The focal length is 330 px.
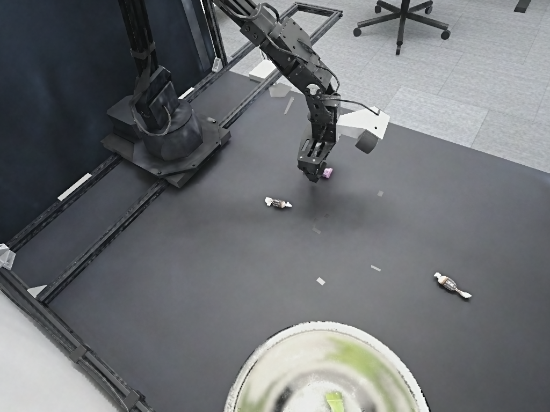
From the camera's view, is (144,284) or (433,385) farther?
(144,284)

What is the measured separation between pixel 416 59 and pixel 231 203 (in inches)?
79.46

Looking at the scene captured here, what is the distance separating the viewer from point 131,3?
509 millimetres

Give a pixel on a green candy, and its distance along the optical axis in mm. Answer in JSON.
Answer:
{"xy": [338, 399], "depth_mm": 461}

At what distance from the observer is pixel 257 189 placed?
0.712m

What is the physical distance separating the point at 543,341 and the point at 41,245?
3.003ft

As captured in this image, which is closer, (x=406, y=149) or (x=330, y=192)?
(x=330, y=192)

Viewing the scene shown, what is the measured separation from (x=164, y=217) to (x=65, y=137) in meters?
0.306

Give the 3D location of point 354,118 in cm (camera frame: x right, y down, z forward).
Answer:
(13.6, -14.9, 56.1)

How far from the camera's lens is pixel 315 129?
1.959 ft

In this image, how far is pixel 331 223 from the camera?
64.2 centimetres

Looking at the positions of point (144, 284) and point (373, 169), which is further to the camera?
point (373, 169)

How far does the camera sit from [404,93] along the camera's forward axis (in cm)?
197.2

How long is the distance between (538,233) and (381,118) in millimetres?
350

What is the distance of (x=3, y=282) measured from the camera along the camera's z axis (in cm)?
62.5

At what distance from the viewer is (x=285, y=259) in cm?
60.8

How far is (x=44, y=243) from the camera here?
2.260 ft

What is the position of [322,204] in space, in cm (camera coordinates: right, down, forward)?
(9.7, -0.3, 67.0)
